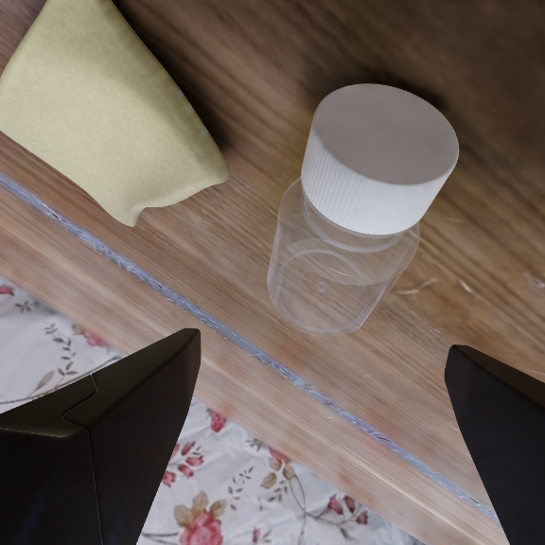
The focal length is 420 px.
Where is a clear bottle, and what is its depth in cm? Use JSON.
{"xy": [354, 276], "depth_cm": 12.0}
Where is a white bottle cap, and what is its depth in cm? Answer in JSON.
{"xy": [389, 138], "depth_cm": 10.2}
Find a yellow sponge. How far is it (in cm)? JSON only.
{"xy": [106, 79], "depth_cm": 15.0}
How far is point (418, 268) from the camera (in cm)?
17.2
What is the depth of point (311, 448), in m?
0.49
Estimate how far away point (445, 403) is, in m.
0.26
